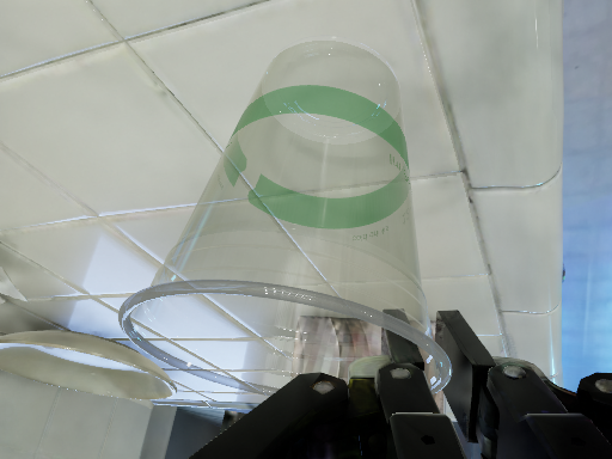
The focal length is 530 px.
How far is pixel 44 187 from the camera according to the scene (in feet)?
1.02

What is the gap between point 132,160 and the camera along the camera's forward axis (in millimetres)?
274

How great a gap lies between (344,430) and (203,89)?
15.6 cm

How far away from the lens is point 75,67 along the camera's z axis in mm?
220

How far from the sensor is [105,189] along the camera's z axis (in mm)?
303

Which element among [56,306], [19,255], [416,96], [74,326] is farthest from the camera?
[74,326]

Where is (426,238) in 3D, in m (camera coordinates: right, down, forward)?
(0.069, 0.005, 0.304)

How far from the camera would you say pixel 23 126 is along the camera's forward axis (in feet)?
0.85

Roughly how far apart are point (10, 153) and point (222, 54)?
0.15m

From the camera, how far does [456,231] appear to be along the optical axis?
0.29 meters

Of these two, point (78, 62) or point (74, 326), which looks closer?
point (78, 62)

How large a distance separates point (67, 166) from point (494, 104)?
220mm

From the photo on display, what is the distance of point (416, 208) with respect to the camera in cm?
27.8

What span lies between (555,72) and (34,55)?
0.674ft

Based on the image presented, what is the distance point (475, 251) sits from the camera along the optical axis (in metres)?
0.31

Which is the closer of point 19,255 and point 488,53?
point 488,53

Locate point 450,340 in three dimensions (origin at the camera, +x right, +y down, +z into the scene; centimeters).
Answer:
(4.0, 3.1, 14.8)

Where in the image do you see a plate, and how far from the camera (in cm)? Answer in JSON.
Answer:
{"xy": [62, 363], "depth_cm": 66.2}

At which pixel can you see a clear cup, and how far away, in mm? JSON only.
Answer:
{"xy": [291, 237], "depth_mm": 127}
